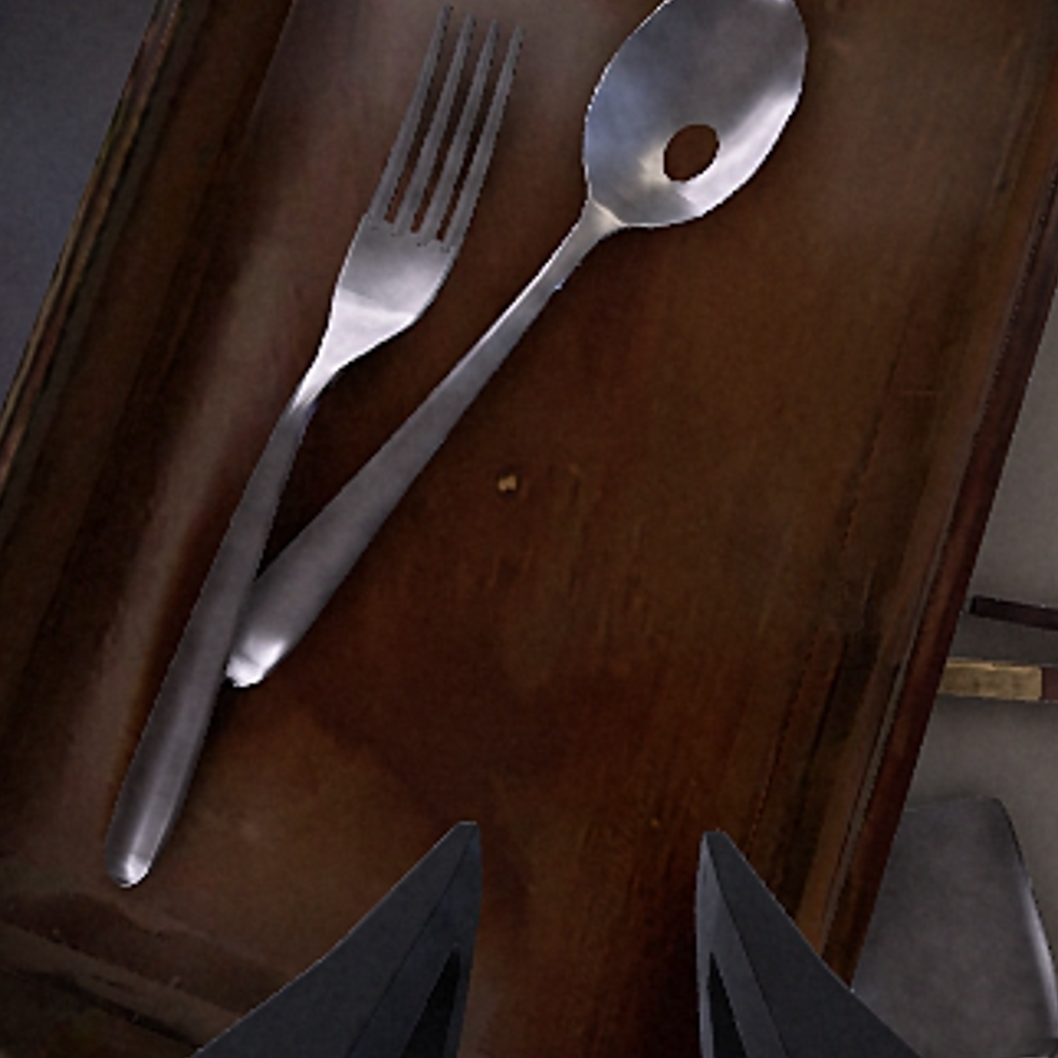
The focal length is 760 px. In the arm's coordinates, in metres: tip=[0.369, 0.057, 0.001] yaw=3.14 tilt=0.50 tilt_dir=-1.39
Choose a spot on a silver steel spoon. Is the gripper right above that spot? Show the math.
Silver steel spoon: pixel (731, 67)
Going straight down, the gripper lands at: (621, 786)
Offset right in the image ≈ 0.018 m
Offset up in the image ≈ 0.153 m
Image right, in the arm's axes = (cos(yaw), sin(yaw)) = (cos(3.14), sin(3.14)) = (-1.000, 0.002)
Image up, in the arm's axes = (-sin(yaw), cos(yaw)) = (-0.002, -1.000)
Move = offset right · image right + offset up · image up = 0.018 · (-1.000, 0.002) + 0.153 · (-0.002, -1.000) = (-0.018, -0.153) m
Target = tip + move = (0.369, 0.057) + (-0.018, -0.153) = (0.351, -0.096) m
Length of the move = √((-0.018)² + (-0.153)²) = 0.154 m
Lined up (within 0.02 m)? 0.154 ≥ 0.02, so no
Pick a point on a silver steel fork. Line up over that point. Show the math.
Silver steel fork: pixel (386, 274)
Going straight down, the gripper lands at: (621, 786)
Offset right in the image ≈ -0.057 m
Offset up in the image ≈ 0.108 m
Image right, in the arm's axes = (cos(yaw), sin(yaw)) = (cos(3.14), sin(3.14)) = (-1.000, 0.002)
Image up, in the arm's axes = (-sin(yaw), cos(yaw)) = (-0.002, -1.000)
Move = offset right · image right + offset up · image up = -0.057 · (-1.000, 0.002) + 0.108 · (-0.002, -1.000) = (0.057, -0.108) m
Target = tip + move = (0.369, 0.057) + (0.057, -0.108) = (0.426, -0.051) m
Length of the move = √(0.057² + (-0.108)²) = 0.122 m
Already lined up (within 0.02 m)? 0.122 ≥ 0.02, so no
